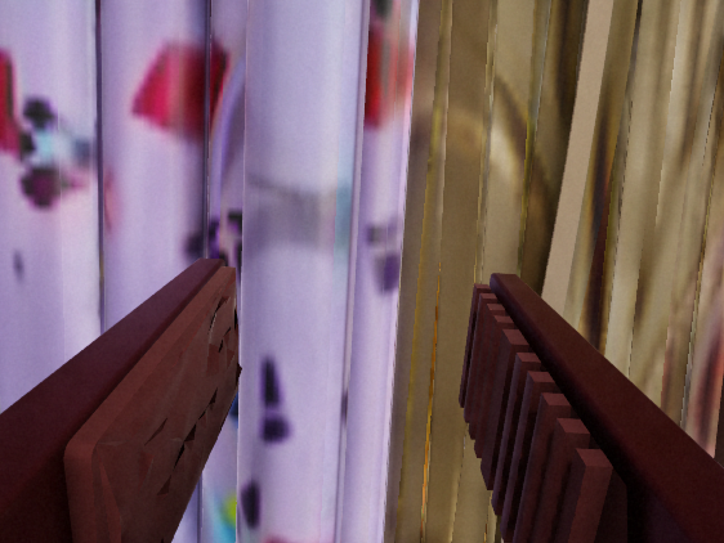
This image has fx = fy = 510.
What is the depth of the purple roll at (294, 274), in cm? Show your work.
Actual span ≈ 2.7 cm
Endpoints: (241, 274), (355, 276)
Span in pixels = √((355 - 241)² + (276 - 274)²) = 114 px
Distance from the camera = focal length · actual span / span in pixels = 510 · 2.7 / 114 = 12.1 cm
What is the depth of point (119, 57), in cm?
12.9
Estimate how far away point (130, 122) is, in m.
0.130
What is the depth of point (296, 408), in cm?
11.7
